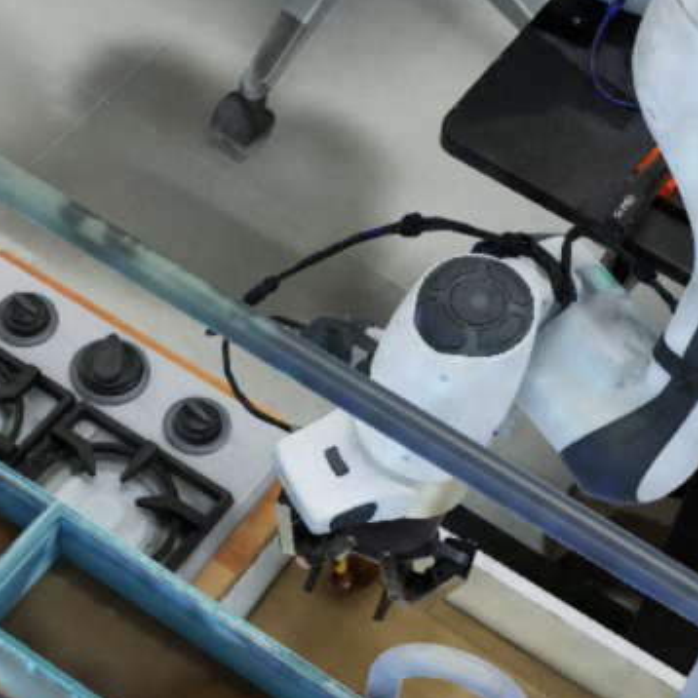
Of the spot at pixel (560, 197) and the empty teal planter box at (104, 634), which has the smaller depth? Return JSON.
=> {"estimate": "empty teal planter box at (104, 634)"}
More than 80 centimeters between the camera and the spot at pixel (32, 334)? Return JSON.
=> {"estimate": true}
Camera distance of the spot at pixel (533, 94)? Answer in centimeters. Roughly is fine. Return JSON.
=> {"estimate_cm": 157}
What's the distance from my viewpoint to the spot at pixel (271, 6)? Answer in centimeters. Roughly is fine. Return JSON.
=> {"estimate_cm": 259}
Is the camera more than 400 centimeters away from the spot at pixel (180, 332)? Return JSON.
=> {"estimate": false}
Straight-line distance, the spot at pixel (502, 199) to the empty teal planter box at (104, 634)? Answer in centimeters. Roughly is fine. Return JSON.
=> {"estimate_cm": 124}
